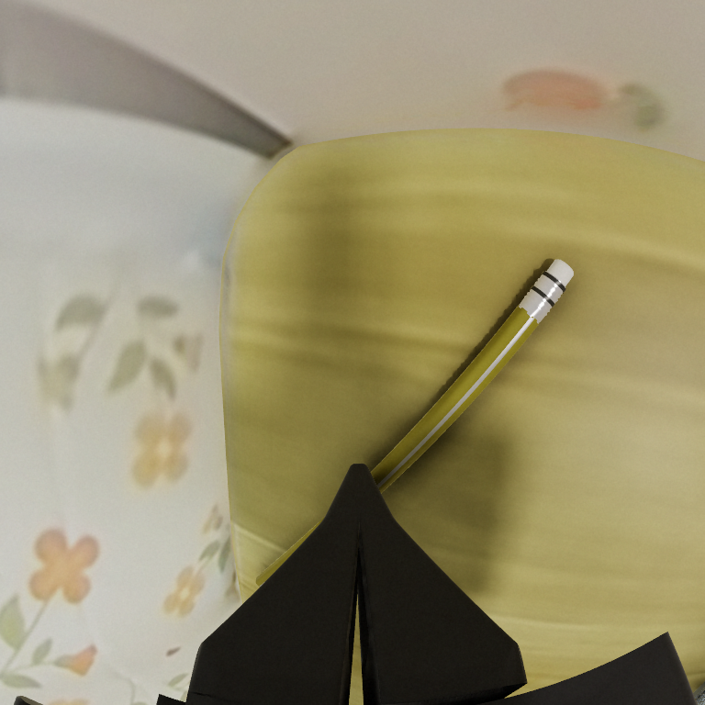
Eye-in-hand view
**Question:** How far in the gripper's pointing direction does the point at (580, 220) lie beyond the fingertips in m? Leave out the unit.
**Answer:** 0.009

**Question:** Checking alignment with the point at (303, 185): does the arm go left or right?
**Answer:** left

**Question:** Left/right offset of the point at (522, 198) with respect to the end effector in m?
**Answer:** right: 0.047

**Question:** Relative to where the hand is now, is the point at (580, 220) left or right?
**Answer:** right

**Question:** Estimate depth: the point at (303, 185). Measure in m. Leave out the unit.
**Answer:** 0.112

